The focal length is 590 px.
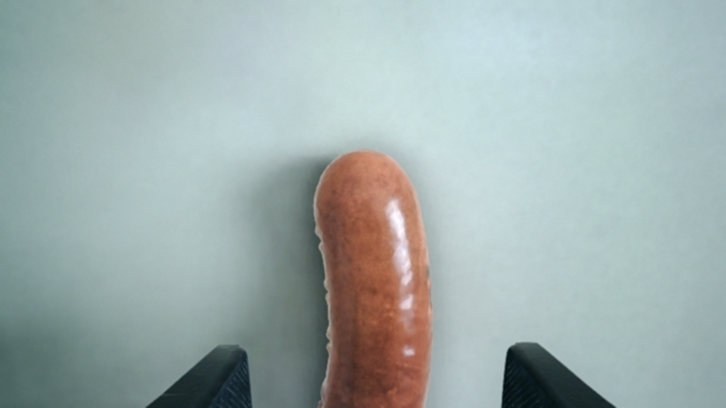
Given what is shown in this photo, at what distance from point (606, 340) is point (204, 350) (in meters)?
0.118

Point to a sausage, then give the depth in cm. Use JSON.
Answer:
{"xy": [395, 263], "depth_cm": 14.5}

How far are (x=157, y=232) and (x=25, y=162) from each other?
0.042 metres

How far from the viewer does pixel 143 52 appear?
0.165 meters

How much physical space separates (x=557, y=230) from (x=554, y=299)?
2.0cm

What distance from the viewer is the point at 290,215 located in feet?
0.557

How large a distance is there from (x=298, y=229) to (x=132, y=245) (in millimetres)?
48

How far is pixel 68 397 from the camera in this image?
0.176 metres

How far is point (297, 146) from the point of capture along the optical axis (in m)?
0.168

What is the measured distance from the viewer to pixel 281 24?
0.164 metres

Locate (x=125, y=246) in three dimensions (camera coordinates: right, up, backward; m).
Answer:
(-0.069, -0.012, -0.171)

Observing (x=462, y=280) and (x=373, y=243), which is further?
(x=462, y=280)

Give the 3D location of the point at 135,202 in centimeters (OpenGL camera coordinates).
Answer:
(-6.5, 0.0, -17.0)

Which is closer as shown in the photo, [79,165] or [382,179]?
[382,179]

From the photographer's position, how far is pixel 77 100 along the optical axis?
0.166 metres

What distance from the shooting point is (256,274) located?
0.172 metres

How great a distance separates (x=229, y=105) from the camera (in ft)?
0.546
